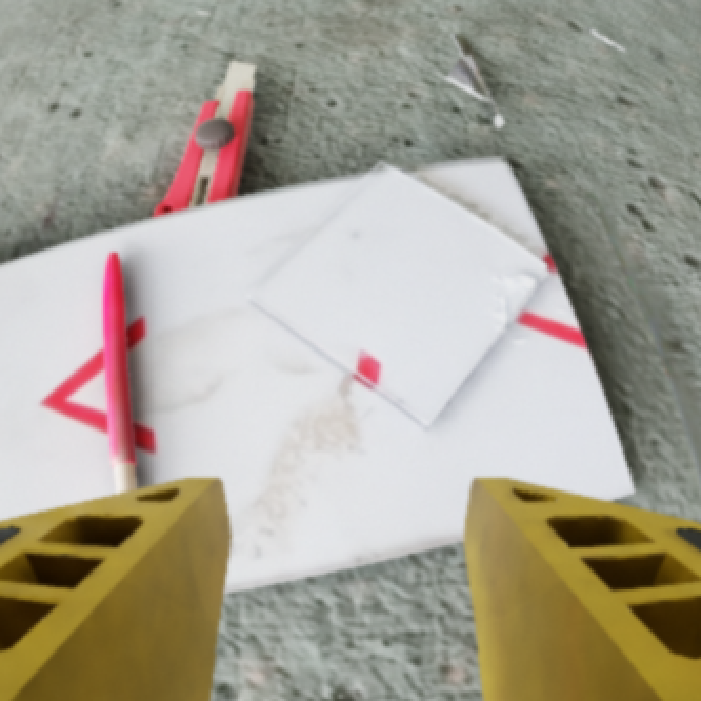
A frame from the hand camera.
1. Fingertip proximity: the red utility knife or the red writing implement? Reply in plain English.
The closer one is the red writing implement.
2. Which way is the small square panel located at [417, 321], left or right of the gripper jaws? Reply in plain English.
Hmm, right.
3. From the tips of the fingers, how far forward along the approach axis is the small square panel located at [417, 321]? Reply in plain English.
I'd say 140 millimeters.
